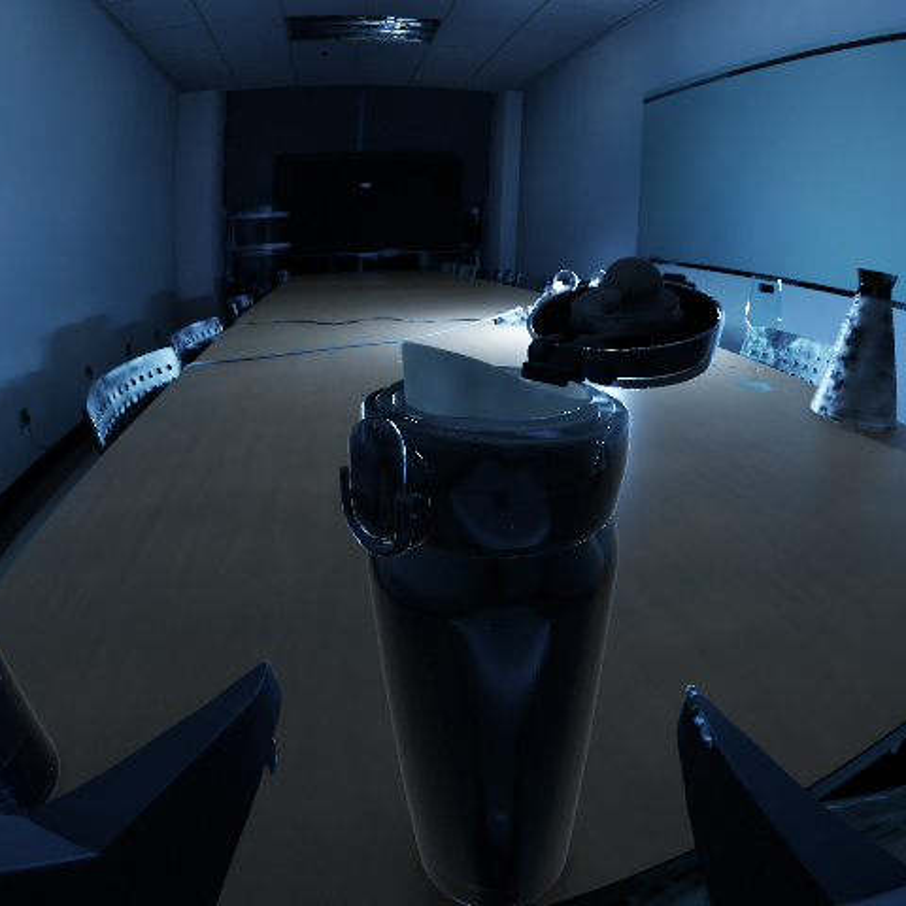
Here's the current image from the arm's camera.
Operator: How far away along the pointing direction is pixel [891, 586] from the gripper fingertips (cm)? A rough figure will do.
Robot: 25
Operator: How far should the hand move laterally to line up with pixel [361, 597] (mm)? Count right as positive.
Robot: -108
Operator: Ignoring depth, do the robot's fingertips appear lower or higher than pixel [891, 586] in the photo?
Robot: Lower
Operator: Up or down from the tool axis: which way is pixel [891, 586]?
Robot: down
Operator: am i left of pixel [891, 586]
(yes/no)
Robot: Yes
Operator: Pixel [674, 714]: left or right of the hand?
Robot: right
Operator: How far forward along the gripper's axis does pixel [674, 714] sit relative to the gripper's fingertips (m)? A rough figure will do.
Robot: 0.13
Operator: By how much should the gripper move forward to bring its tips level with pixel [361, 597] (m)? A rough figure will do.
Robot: 0.24
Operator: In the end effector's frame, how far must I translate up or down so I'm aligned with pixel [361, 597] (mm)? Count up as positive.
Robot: -150
